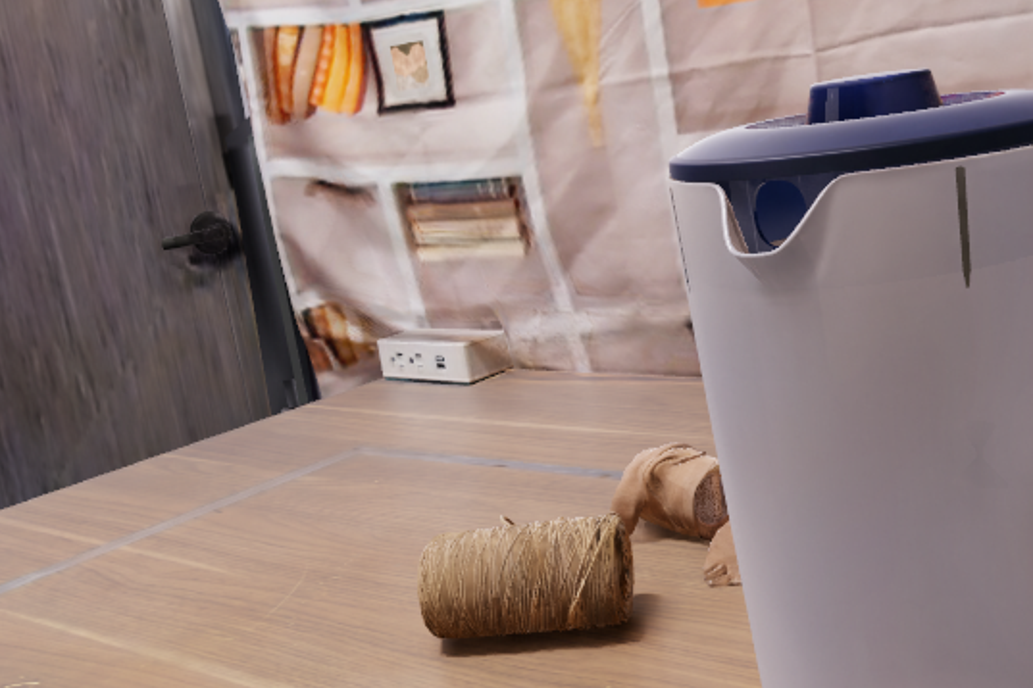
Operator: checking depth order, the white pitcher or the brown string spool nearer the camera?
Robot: the white pitcher
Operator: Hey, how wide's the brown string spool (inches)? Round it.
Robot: about 2 inches
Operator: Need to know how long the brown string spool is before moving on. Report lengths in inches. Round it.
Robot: about 5 inches
